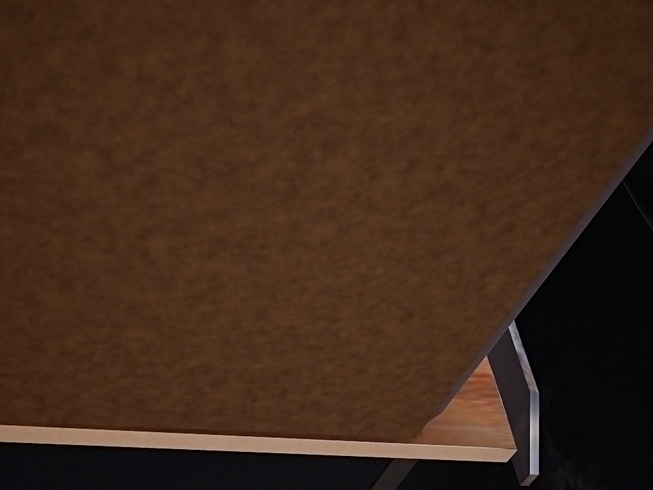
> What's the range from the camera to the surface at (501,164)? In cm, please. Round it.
32 cm
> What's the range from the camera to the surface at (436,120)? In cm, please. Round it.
30 cm
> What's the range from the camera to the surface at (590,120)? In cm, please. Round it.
32 cm
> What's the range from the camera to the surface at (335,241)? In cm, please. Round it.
34 cm
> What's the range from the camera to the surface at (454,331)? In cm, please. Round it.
39 cm
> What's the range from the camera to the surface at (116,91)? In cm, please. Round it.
27 cm
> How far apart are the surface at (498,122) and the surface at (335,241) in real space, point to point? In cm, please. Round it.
7 cm
